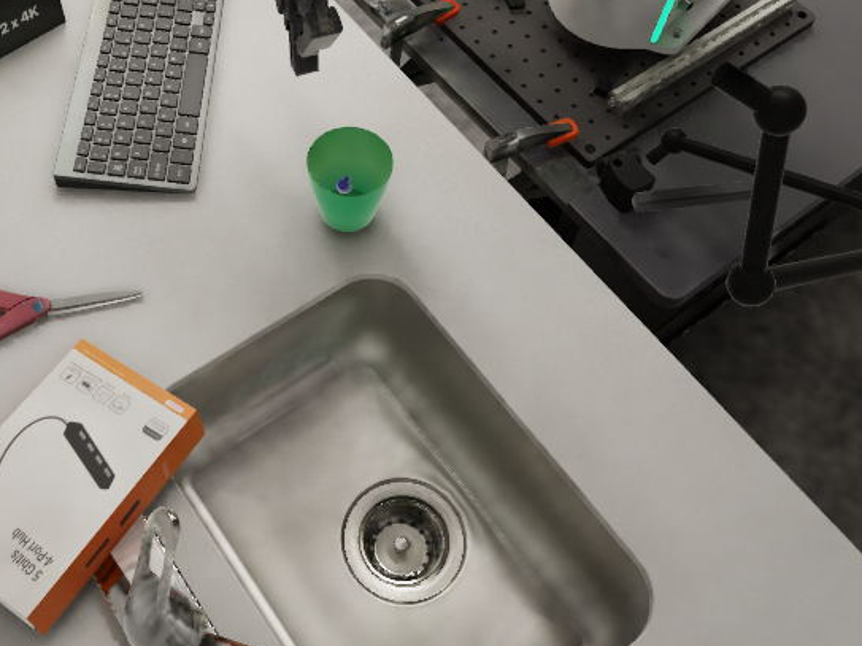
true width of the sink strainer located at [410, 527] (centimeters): 7.9
